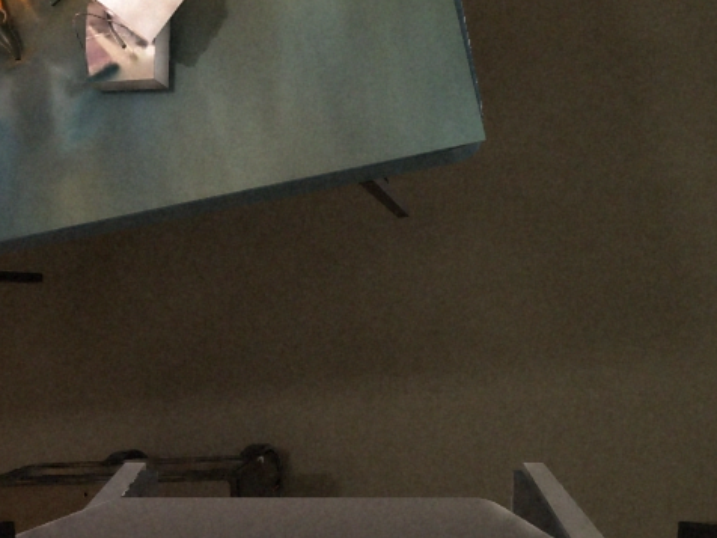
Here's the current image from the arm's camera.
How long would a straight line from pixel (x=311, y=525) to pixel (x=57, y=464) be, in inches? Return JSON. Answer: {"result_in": 46.7}
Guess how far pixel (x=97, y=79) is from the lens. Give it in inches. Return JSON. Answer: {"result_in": 17.2}
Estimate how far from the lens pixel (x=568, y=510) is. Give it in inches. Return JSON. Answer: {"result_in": 3.8}
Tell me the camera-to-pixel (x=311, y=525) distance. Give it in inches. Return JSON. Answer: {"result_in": 0.9}
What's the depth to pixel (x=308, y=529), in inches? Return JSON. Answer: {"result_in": 0.8}
